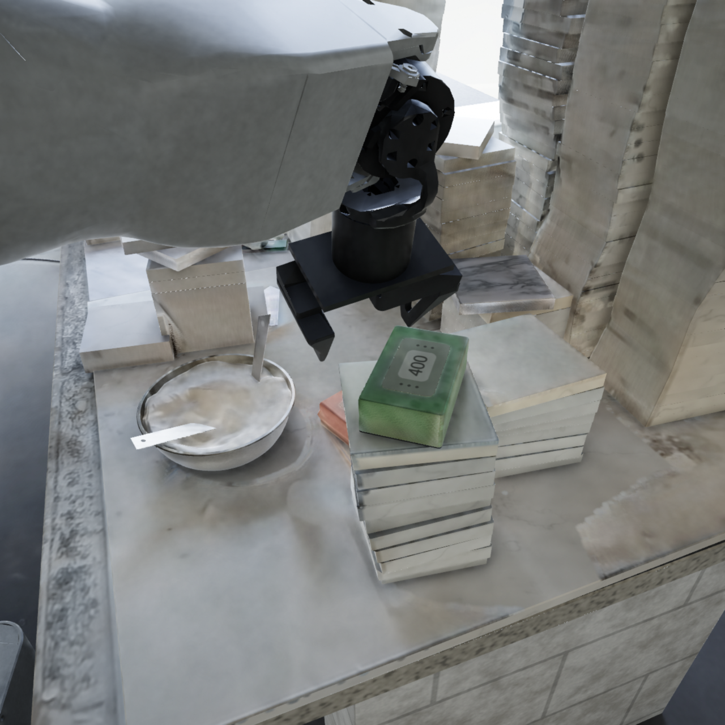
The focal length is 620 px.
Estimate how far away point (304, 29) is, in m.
0.258
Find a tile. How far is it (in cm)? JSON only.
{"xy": [144, 340], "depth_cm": 71.7}
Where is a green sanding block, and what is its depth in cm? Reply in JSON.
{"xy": [421, 360], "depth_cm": 44.1}
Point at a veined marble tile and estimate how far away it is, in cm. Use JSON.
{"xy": [504, 273], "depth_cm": 68.7}
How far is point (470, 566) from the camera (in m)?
0.502
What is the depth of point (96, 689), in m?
0.439
